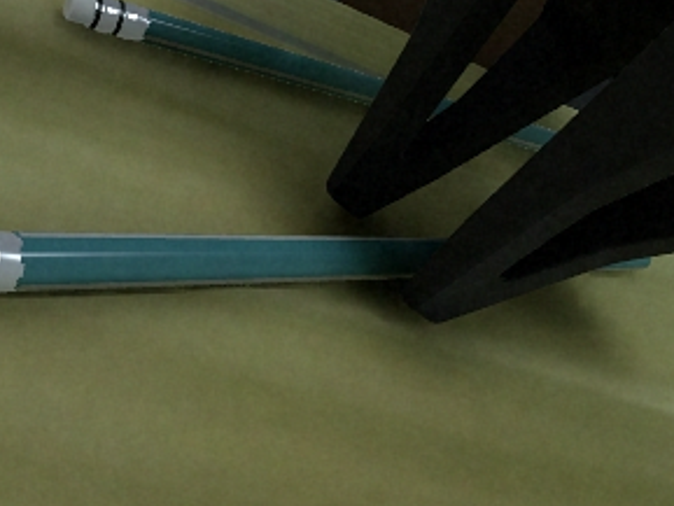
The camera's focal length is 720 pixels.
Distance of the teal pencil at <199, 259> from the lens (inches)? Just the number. 4.0
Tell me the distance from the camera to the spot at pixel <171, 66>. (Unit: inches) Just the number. 6.0
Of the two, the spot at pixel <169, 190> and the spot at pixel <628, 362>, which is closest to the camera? spot at pixel <169, 190>
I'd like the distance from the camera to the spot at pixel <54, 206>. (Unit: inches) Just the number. 4.0
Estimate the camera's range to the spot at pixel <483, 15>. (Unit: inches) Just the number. 4.8
